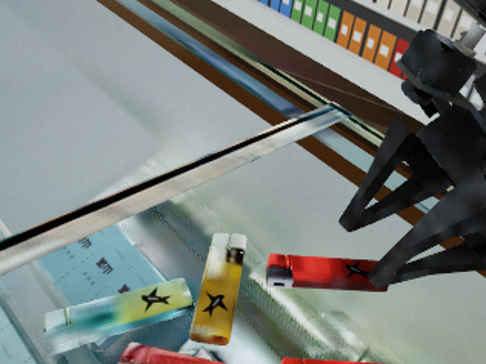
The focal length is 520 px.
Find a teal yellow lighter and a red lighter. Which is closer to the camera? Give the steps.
Teal yellow lighter: pixel (62, 326), depth ≈ 28.4 cm
Red lighter: pixel (342, 280), depth ≈ 34.0 cm
Comparison: 28.4 < 34.0
Closer: teal yellow lighter
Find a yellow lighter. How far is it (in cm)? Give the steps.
Pixel: (216, 294)
Edge pixels: (201, 284), (238, 292)
Size in the image = √((238 − 201)² + (292 − 284)²) = 38 px
Real size ≈ 2.3 cm
Distance = focal length × real size ÷ size in the image = 520 × 2.3 ÷ 38 = 31.5 cm
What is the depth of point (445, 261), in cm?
31.1
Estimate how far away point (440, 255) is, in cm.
31.5
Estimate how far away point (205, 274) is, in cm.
32.7
